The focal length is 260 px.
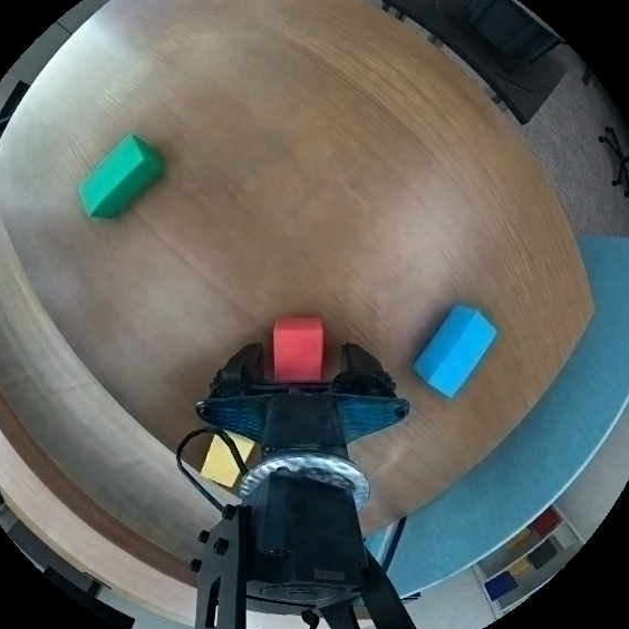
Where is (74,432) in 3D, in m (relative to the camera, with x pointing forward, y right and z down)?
(0.126, -0.191, 0.099)

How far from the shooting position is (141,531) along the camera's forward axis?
112 millimetres

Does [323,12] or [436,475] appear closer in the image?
[323,12]

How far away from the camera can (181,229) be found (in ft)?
0.521

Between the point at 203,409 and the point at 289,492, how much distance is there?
0.224 ft

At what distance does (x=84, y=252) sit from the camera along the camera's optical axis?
0.510ft

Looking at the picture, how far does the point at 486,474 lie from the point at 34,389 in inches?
25.42

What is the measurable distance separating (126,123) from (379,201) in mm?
223

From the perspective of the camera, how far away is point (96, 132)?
13.0cm

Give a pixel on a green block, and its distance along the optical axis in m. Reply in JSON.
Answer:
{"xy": [128, 170], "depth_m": 0.119}

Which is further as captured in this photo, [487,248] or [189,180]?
[487,248]

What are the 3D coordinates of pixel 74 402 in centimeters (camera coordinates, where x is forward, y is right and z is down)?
(14.4, -20.6, 8.0)

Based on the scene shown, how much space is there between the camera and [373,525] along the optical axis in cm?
24.2

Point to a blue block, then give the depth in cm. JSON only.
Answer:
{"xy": [455, 360], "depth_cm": 16.0}

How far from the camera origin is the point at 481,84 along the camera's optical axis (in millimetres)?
723

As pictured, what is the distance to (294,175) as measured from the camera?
6.13 inches

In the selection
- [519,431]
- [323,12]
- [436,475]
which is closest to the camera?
[323,12]

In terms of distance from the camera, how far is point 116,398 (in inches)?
7.37

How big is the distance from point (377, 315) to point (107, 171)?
0.222m
